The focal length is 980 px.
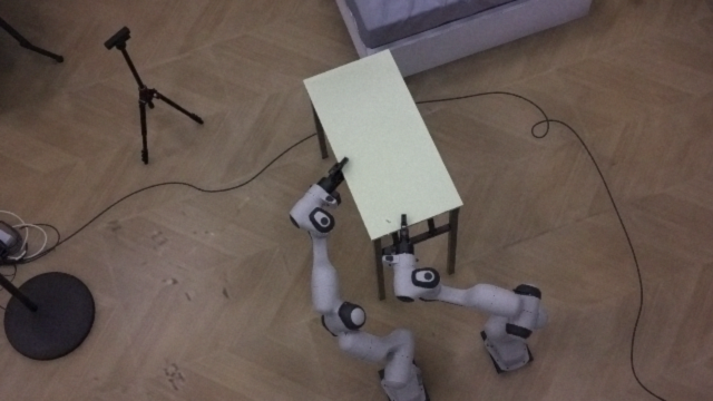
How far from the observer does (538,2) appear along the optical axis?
4.855 m

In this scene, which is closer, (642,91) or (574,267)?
(574,267)

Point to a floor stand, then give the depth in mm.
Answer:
(68,302), 4621 mm

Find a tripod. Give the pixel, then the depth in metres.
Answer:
(145,98), 4.617 metres

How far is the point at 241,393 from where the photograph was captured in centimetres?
443.9

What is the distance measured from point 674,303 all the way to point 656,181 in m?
0.617

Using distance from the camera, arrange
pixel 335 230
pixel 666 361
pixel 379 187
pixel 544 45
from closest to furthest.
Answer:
pixel 379 187 → pixel 666 361 → pixel 335 230 → pixel 544 45

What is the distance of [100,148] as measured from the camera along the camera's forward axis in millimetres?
4976

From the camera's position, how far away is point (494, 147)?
4860mm

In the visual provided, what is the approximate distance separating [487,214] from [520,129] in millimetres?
490

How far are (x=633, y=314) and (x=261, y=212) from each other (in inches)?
71.44

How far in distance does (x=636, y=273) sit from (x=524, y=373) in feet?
2.362

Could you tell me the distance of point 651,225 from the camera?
4.653 m

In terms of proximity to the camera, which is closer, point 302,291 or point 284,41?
point 302,291

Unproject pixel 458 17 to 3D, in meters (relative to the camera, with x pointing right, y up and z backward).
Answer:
(0.496, 0.891, -4.779)

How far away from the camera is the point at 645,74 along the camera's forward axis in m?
4.978

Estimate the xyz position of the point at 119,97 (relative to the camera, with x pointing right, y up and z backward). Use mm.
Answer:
(-1226, 534, -5090)

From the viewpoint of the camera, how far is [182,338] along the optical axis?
455.7 cm

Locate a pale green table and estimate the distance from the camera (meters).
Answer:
(378, 166), 4.016 meters

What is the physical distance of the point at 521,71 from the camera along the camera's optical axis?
502.2 centimetres
